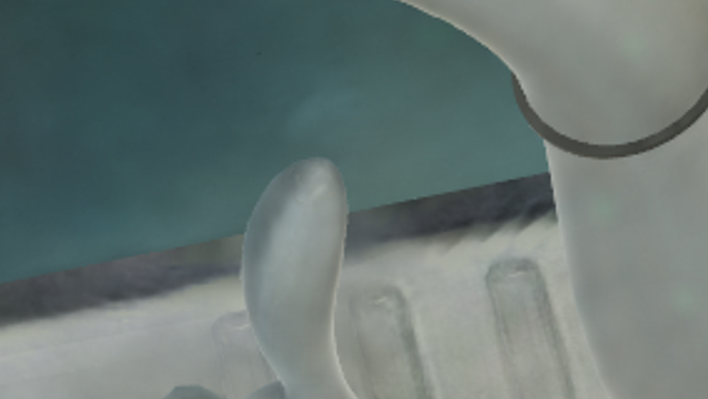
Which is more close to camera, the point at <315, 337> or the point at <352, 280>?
the point at <315, 337>
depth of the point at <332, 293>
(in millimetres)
570 mm
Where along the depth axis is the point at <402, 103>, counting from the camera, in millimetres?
603 mm
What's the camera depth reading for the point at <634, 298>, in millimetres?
505 mm
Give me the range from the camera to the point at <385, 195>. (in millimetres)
626 mm
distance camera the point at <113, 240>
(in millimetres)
619 mm
